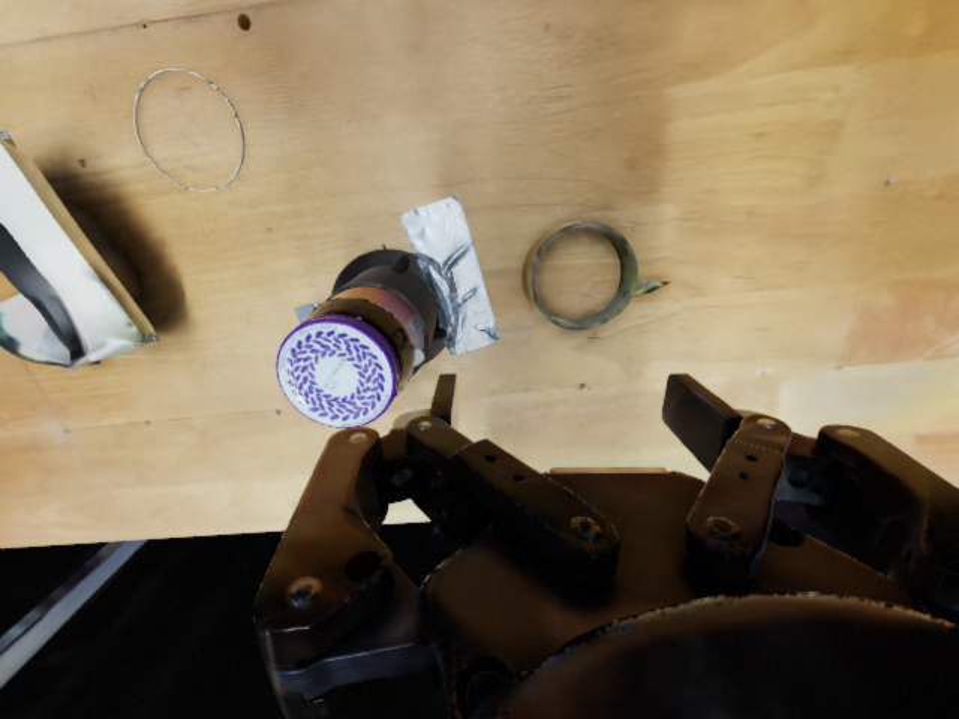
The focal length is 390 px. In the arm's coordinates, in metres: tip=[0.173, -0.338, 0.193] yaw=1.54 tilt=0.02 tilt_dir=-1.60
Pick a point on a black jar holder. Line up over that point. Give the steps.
Black jar holder: pixel (375, 271)
Going straight down, the gripper lands at: (524, 296)
Offset right in the picture ≈ -0.115 m
Offset up in the picture ≈ 0.027 m
Picture right, in the arm's axes = (cos(yaw), sin(yaw)) = (cos(1.54), sin(1.54)) = (0.031, 1.000)
Picture up, in the arm's axes = (-sin(yaw), cos(yaw)) = (-1.000, 0.031)
Move = offset right × picture right + offset up × picture up = -0.115 × (0.031, 1.000) + 0.027 × (-1.000, 0.031) = (-0.031, -0.114) m
Goal = tip + move = (0.173, -0.338) + (-0.031, -0.114) = (0.142, -0.452) m
Distance to move = √((-0.031)² + (-0.114)²) = 0.118 m
Lined up to begin with (within 0.02 m)? 0.118 ≥ 0.02, so no
